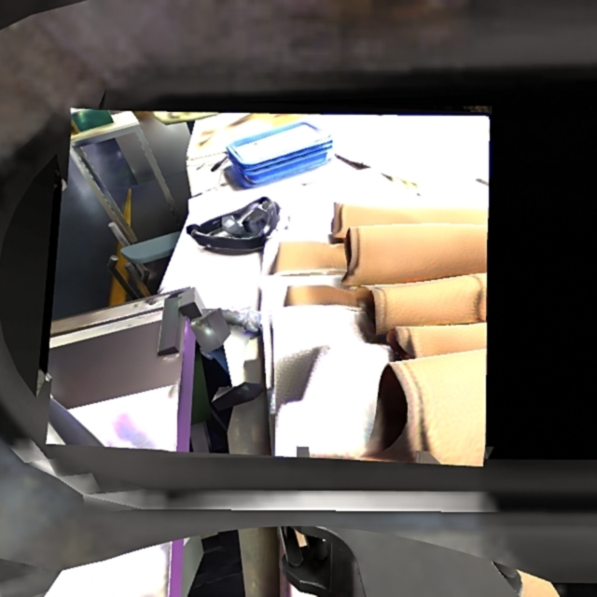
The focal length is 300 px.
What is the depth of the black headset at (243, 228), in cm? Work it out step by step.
Physical size ≈ 17.0 cm
Opposite edges: (200, 245), (279, 214)
Apparent size = √((279 - 200)² + (245 - 214)²) = 85 px
Distance = focal length · physical size / apparent size = 300 · 17.0 / 85 = 60.0 cm
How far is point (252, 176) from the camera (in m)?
0.826
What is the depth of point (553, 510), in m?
0.015
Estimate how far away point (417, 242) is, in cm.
41.8
